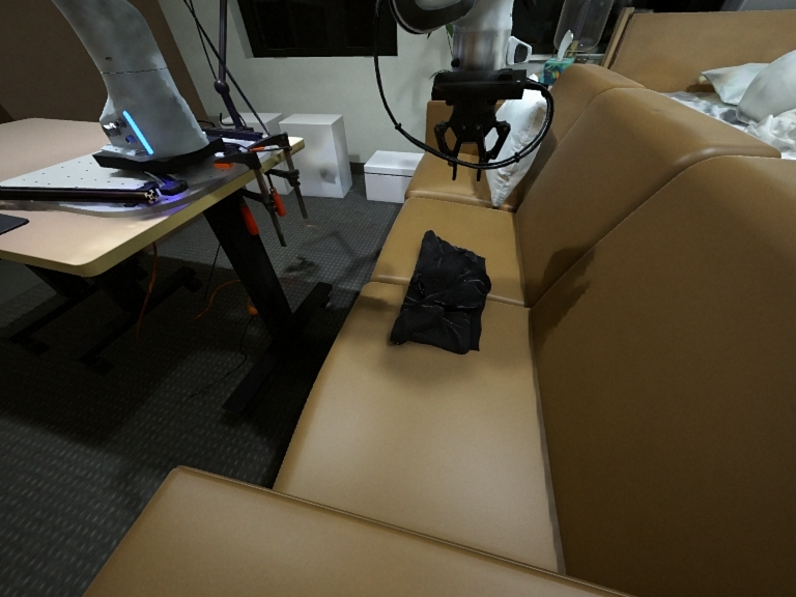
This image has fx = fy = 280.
### Ignore everything else; how wide is the black garment? Use a full sentence.
Edge to edge, the black garment spans about 0.21m.

### Which one is closer to the lens, the white lidded box seen at (x=397, y=190) or the black garment, in this image? Use a full sentence.
Depth-wise, of the white lidded box seen at (x=397, y=190) and the black garment, the nearer is the black garment.

### How far is the white box lid seen at (x=402, y=166) from me, looking through this camera? Use a full sentence.
In camera coordinates, the white box lid seen at (x=402, y=166) has a depth of 2.00m.

